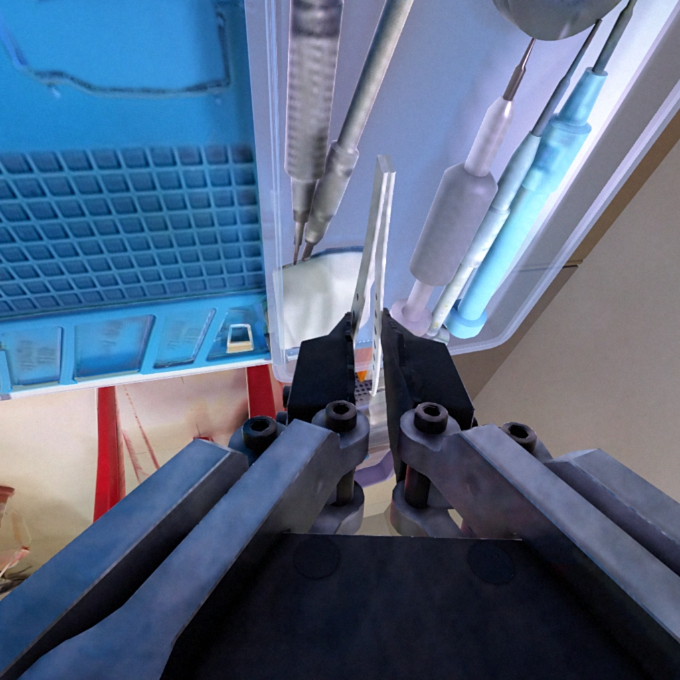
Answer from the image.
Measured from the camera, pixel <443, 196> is five inches away.
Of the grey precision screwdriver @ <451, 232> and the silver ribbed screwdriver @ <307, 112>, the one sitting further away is the grey precision screwdriver.
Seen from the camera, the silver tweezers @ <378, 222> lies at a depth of four inches.
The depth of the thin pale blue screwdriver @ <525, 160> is five inches.
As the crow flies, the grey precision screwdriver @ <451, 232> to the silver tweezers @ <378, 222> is two inches.
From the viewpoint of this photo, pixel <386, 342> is four inches away.
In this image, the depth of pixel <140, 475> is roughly fifty inches.
